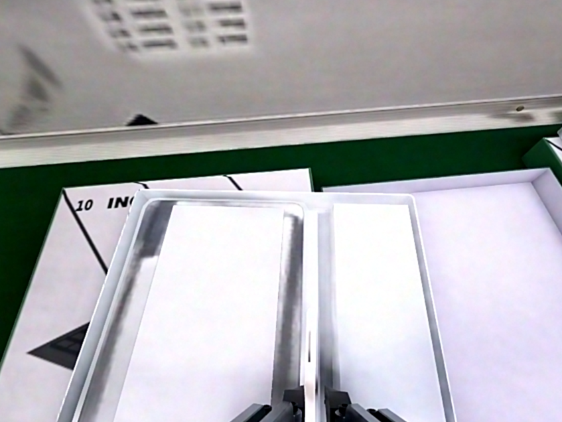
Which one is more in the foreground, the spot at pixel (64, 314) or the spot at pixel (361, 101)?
the spot at pixel (64, 314)

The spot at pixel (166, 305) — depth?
approx. 0.227 m

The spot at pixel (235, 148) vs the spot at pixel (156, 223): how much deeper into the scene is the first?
approx. 0.111 m

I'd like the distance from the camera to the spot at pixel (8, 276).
approx. 0.311 m

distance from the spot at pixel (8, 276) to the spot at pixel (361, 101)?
approx. 0.447 m

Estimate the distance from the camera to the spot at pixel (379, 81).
approx. 0.329 m

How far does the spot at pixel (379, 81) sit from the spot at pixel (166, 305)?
approx. 0.329 m

